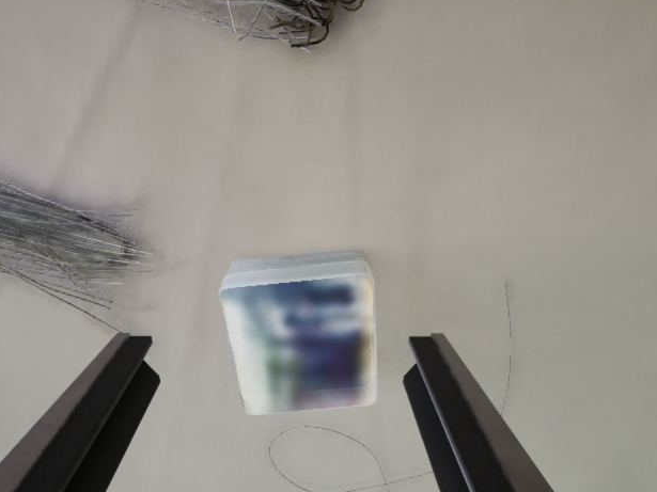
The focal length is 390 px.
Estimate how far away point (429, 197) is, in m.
0.180
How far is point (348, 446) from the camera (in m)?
0.249
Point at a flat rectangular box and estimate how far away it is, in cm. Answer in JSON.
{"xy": [236, 264], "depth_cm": 18.5}
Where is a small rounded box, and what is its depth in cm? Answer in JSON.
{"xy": [285, 366], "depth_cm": 18.5}
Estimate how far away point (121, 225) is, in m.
0.184
